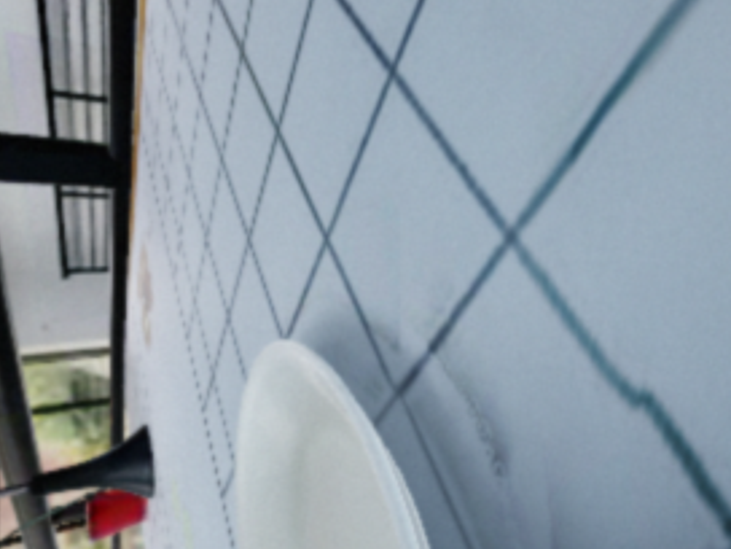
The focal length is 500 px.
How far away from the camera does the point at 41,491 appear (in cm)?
66.9

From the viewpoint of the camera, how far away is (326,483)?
0.18 meters

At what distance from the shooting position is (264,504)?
0.22 metres

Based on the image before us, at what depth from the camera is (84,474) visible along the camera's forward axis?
687 millimetres

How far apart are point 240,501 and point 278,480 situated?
24 millimetres

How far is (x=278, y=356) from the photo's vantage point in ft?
0.57

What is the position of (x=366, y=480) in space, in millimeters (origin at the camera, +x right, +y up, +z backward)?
(3, -63, -155)

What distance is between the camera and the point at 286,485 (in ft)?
0.70

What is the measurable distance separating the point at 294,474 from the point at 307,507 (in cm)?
1.4

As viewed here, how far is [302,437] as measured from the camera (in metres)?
0.20

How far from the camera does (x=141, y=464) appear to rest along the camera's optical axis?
2.273ft

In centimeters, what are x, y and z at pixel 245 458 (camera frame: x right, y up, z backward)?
(-4.7, -7.8, -22.1)

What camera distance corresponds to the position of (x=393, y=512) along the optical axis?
0.339 feet

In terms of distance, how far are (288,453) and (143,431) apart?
1.934ft

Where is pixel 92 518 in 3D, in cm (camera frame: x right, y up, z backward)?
(-36.1, -33.5, -74.1)
